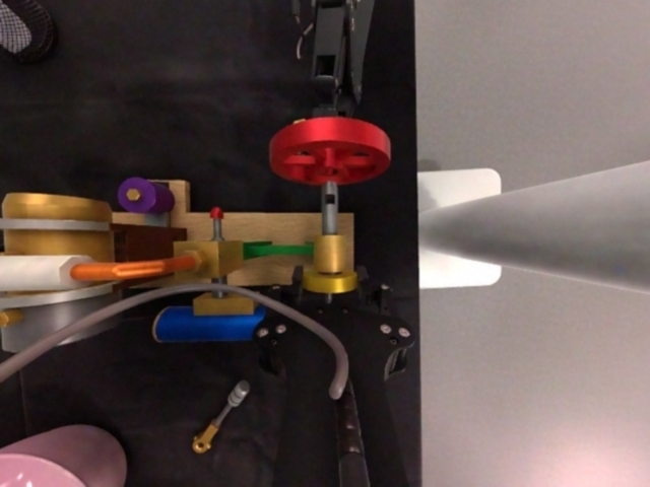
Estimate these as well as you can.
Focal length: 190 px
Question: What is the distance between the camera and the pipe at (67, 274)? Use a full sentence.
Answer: In this image, the depth of the pipe at (67, 274) is roughly 8.4 cm.

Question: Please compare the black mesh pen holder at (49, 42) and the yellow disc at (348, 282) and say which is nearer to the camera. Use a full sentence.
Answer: Of the two, the black mesh pen holder at (49, 42) and the yellow disc at (348, 282), the one nearest the camera is the yellow disc.

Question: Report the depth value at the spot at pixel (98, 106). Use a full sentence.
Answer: In camera coordinates, the spot at pixel (98, 106) has a depth of 24.3 cm.

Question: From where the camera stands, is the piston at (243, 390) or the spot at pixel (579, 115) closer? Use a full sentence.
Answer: Comparing the piston at (243, 390) with the spot at pixel (579, 115), the nearer to the camera is the piston at (243, 390).

